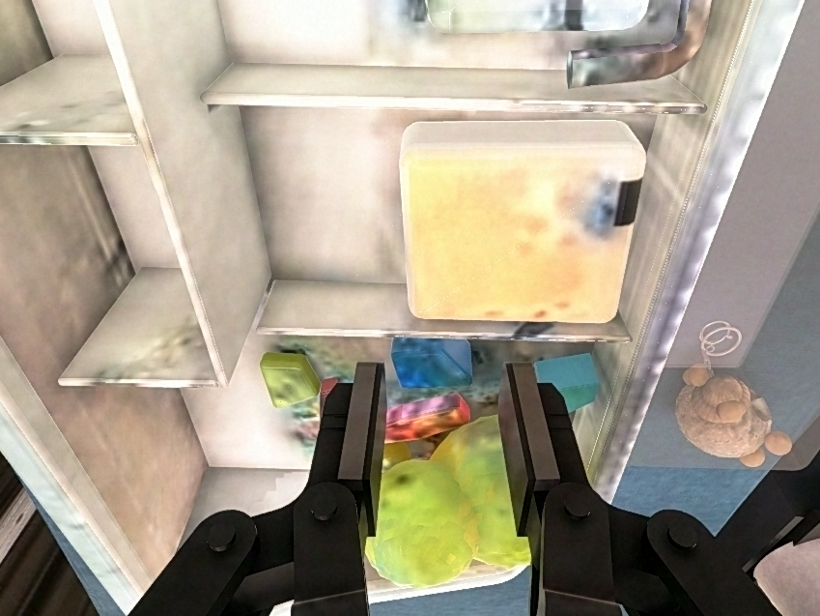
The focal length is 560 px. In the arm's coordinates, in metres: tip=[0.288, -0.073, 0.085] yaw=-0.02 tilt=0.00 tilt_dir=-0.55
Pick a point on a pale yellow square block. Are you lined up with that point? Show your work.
Pale yellow square block: at (464, 188)
Going straight down, the gripper lands at: (442, 368)
Error right in the image ~ 0.004 m
Error up in the image ~ 0.055 m
Image right, in the arm's axes = (cos(yaw), sin(yaw)) = (cos(-0.02), sin(-0.02)) = (1.000, -0.020)
Image up, in the arm's axes = (-sin(yaw), cos(yaw)) = (0.020, 1.000)
Move = error right * image right + error up * image up = 0.004 * (1.000, -0.020) + 0.055 * (0.020, 1.000) = (0.005, 0.055) m
Target = tip + move = (0.288, -0.073) + (0.005, 0.055) = (0.293, -0.018) m
Distance to move = sqrt(0.005**2 + 0.055**2) = 0.055 m
Lined up (within 0.02 m)? 0.055 >= 0.02, so no
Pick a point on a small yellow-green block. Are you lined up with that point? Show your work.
Small yellow-green block: at (278, 372)
Going straight down, the gripper lands at: (442, 368)
Error right in the image ~ -0.050 m
Error up in the image ~ -0.014 m
Image right, in the arm's axes = (cos(yaw), sin(yaw)) = (cos(-0.02), sin(-0.02)) = (1.000, -0.020)
Image up, in the arm's axes = (-sin(yaw), cos(yaw)) = (0.020, 1.000)
Move = error right * image right + error up * image up = -0.050 * (1.000, -0.020) + (-0.014) * (0.020, 1.000) = (-0.050, -0.013) m
Target = tip + move = (0.288, -0.073) + (-0.050, -0.013) = (0.238, -0.086) m
Distance to move = sqrt((-0.050)**2 + (-0.013)**2) = 0.052 m
Lined up (within 0.02 m)? 0.052 >= 0.02, so no
